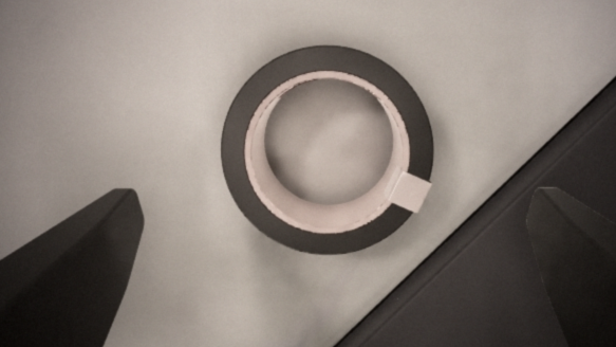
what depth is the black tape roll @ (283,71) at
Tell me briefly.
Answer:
That's 112 millimeters.
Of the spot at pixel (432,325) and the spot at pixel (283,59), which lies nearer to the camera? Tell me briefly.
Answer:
The spot at pixel (283,59), I think.
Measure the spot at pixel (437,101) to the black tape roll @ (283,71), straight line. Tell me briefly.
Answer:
48 millimeters
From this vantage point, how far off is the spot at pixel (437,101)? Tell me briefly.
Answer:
I'd estimate 131 millimeters.
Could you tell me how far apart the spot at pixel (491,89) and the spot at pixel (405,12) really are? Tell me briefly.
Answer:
The distance is about 34 millimeters.
